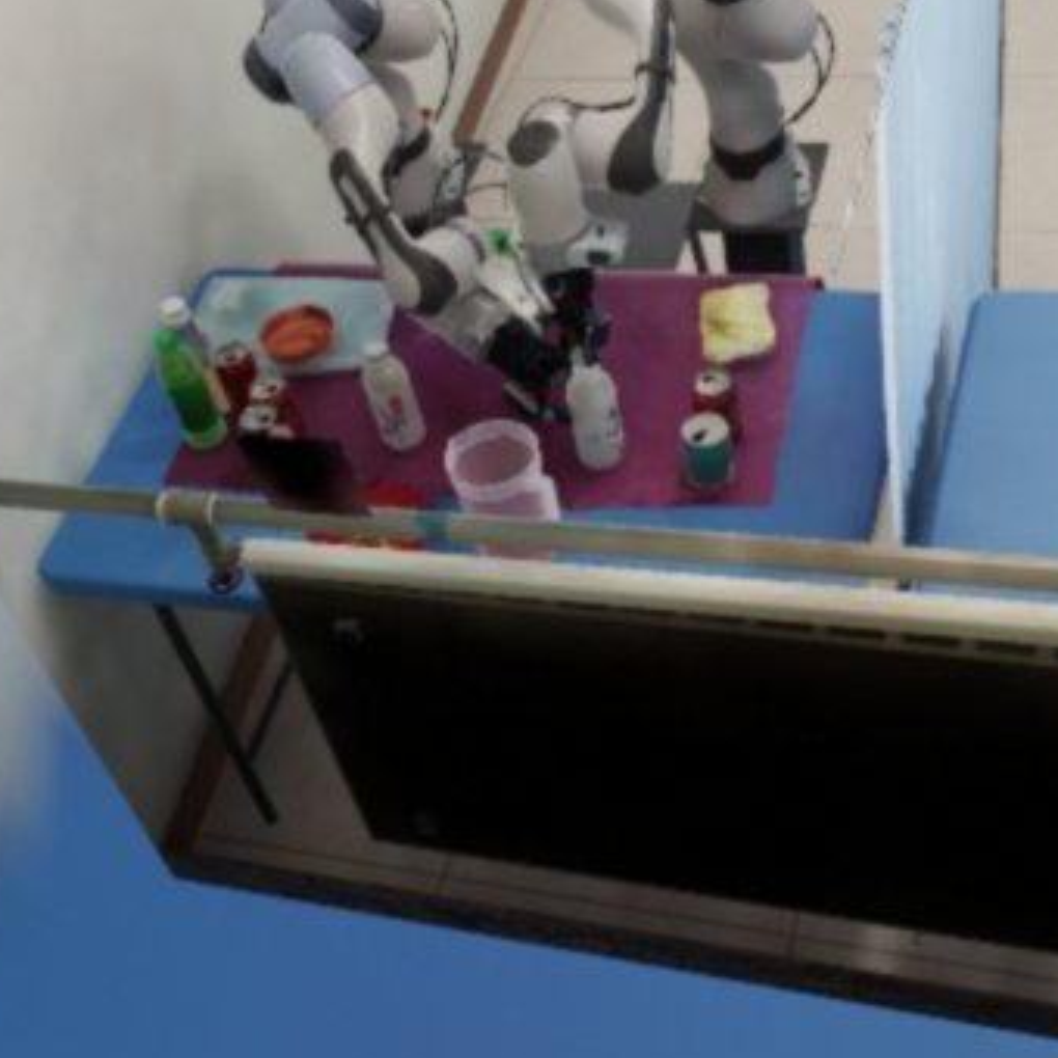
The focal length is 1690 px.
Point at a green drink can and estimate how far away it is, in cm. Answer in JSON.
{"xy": [711, 465], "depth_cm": 231.4}
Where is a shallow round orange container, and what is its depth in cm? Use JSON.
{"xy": [287, 331], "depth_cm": 274.5}
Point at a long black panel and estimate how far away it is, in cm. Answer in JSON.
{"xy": [514, 704], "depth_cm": 229.7}
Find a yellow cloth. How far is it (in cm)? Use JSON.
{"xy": [739, 318], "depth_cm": 252.2}
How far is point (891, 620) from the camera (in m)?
1.94
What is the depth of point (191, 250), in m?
2.99
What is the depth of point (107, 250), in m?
2.72
